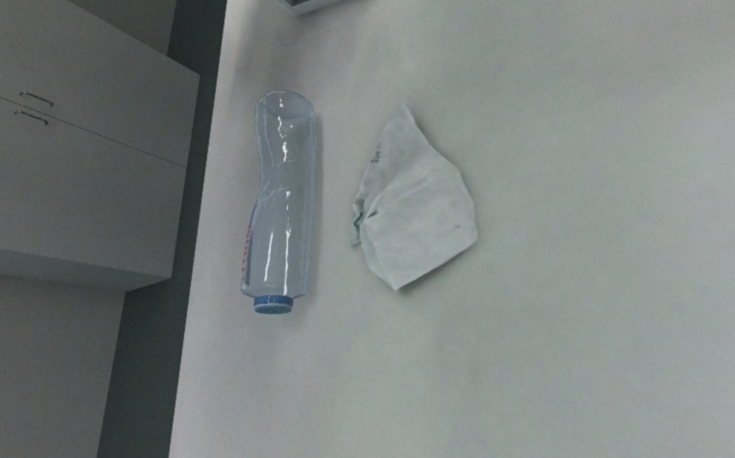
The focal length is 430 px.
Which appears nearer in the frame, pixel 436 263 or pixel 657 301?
pixel 657 301

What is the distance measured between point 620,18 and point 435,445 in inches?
12.45

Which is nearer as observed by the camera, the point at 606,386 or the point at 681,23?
the point at 606,386

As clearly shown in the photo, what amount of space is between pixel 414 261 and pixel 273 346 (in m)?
0.188

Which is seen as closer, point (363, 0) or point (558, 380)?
point (558, 380)

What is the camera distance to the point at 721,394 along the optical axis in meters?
0.195

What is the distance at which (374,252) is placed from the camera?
31.2cm

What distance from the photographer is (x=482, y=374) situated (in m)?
0.279

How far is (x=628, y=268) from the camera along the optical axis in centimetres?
23.8

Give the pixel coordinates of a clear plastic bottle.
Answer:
(288, 137)

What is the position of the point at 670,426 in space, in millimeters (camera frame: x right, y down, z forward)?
(156, 102, 205)

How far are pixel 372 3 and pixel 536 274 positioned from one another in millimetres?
346

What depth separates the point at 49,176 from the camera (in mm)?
1934

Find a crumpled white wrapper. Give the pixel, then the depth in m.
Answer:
(404, 231), 0.313 m

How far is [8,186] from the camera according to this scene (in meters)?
1.823

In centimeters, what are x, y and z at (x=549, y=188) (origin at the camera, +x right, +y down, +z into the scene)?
(12.4, -2.7, 28.2)

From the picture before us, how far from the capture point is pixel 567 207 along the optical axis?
27.1 cm

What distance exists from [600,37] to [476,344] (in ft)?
0.747

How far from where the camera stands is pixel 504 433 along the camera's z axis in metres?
0.259
